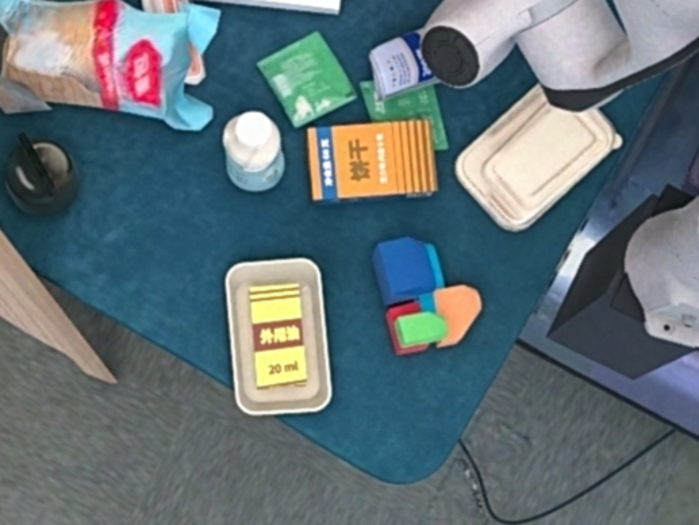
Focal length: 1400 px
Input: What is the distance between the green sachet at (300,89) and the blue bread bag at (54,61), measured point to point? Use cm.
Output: ~30 cm
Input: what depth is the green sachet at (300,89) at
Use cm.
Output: About 173 cm.
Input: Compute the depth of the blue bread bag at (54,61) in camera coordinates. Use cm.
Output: Looks like 162 cm.
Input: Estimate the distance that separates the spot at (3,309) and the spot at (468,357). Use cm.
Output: Roughly 80 cm.
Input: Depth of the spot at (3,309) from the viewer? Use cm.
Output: Approximately 212 cm.
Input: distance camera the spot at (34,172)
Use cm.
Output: The camera is 163 cm from the spot at (34,172).
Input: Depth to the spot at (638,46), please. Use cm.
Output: 128 cm.
